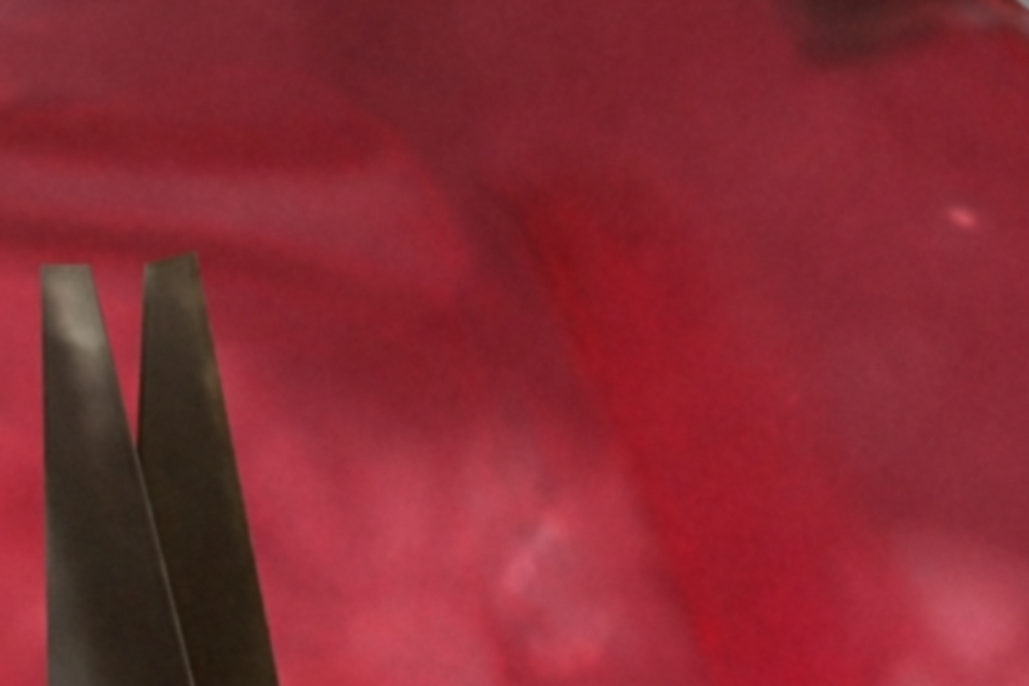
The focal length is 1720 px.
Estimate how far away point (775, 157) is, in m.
0.318
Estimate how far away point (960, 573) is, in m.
0.318
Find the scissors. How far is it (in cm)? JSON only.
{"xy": [168, 585], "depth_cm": 13.7}
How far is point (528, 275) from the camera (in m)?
0.321
